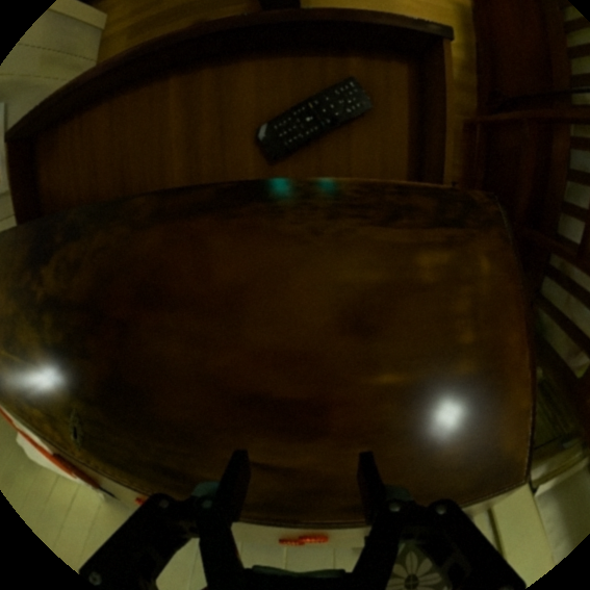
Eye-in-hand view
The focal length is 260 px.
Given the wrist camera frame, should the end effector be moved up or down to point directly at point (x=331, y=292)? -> Up.
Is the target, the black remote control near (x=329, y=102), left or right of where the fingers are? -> Right.
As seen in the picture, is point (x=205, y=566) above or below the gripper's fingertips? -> Below.
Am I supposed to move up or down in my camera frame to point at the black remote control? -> Up.
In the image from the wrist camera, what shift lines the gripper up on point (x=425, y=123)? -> 174 mm right, 323 mm up.
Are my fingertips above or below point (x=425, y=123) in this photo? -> Below.
